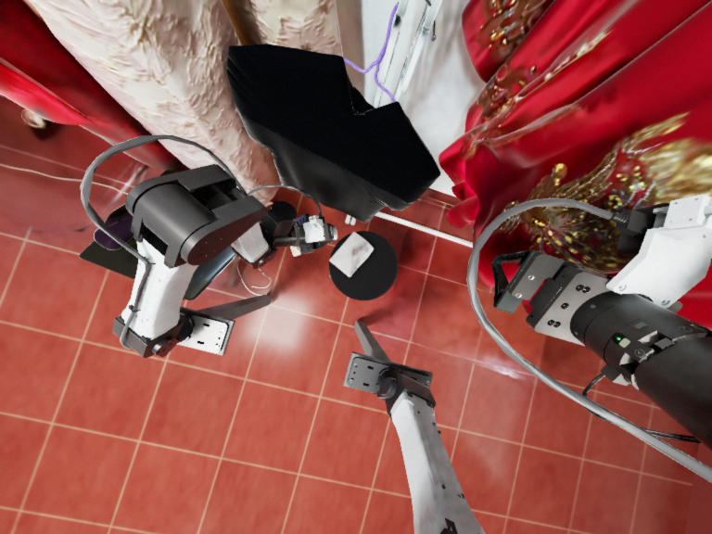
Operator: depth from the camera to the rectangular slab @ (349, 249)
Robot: About 78.6 cm.
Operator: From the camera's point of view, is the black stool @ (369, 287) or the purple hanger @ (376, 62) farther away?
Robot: The black stool.
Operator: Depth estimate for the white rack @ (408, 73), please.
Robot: About 30.2 cm.
